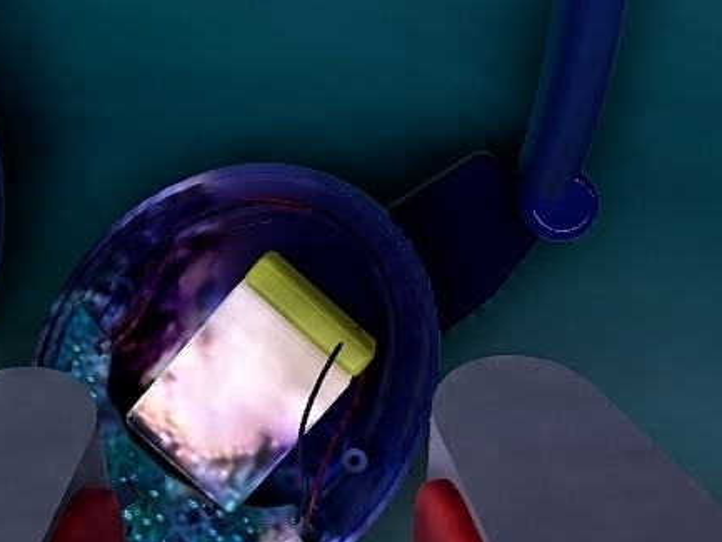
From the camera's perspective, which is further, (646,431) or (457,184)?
(646,431)

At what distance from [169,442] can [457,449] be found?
0.087 meters

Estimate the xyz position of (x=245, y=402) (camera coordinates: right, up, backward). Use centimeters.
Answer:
(-2.0, -2.3, -18.7)

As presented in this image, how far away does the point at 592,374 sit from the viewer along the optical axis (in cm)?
20.7

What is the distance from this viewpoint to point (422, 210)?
188 millimetres

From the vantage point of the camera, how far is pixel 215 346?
0.609ft

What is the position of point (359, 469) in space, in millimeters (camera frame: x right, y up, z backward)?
(-1, -34, -189)

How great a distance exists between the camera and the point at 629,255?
0.664 feet

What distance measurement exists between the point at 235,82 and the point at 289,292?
42 mm

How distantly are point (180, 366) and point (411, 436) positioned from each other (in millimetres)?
41

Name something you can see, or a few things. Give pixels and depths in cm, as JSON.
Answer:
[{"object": "dark blue headphones", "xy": [232, 471], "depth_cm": 18.9}]

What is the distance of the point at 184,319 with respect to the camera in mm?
197

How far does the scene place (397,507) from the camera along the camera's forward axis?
0.212 metres

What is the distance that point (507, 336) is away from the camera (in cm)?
20.6

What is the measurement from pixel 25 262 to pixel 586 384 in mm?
122

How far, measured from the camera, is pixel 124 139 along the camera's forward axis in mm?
201
